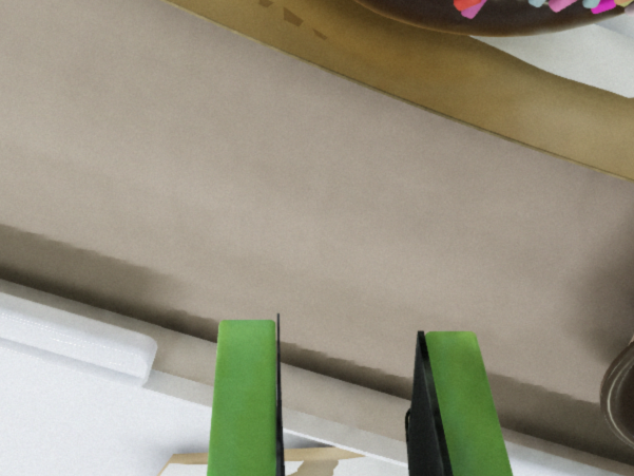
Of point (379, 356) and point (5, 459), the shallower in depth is point (379, 356).
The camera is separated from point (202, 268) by 234 millimetres.
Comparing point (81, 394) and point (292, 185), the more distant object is point (81, 394).
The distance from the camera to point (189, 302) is 246 millimetres.
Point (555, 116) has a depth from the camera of 152 millimetres.
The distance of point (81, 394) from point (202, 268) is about 82 millimetres.
